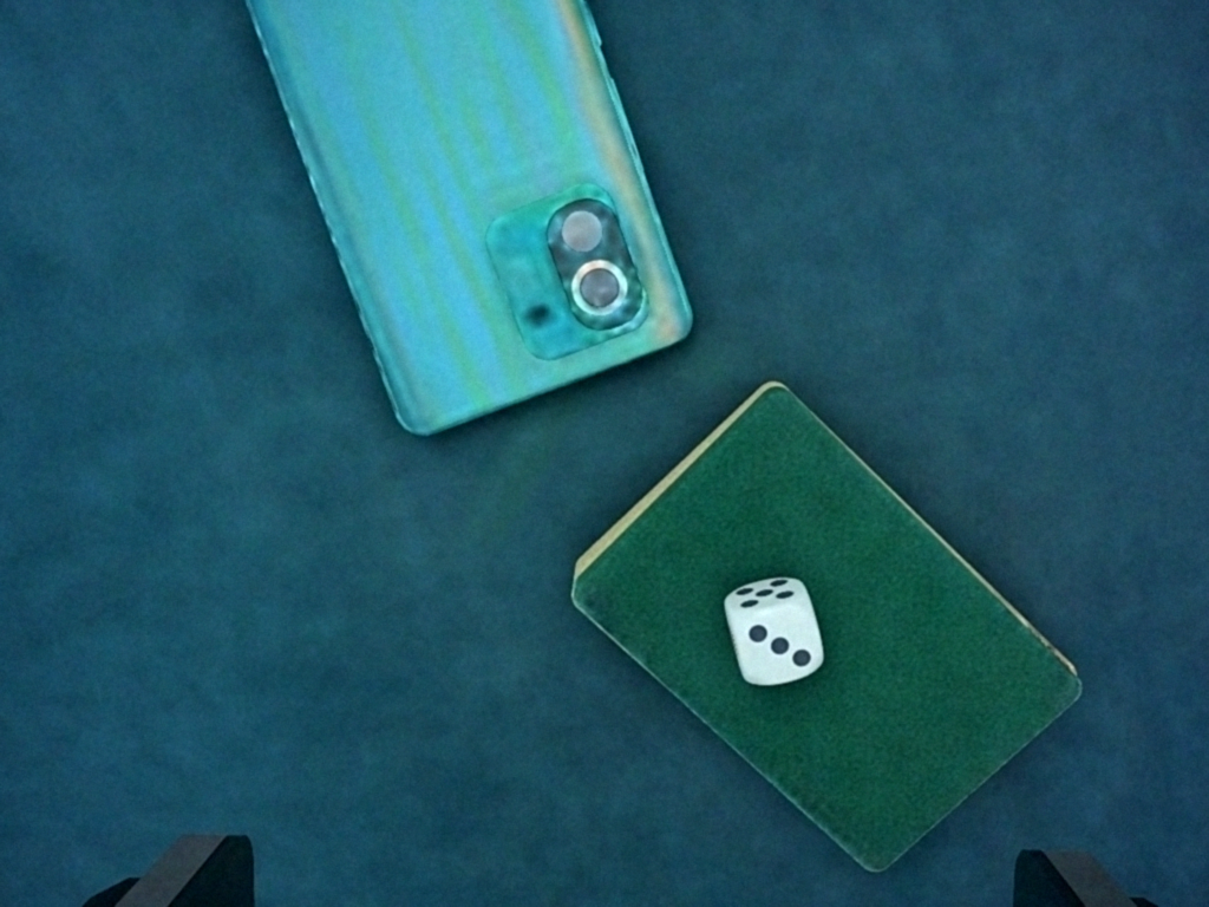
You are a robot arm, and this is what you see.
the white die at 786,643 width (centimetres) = 2
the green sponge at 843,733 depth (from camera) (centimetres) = 29
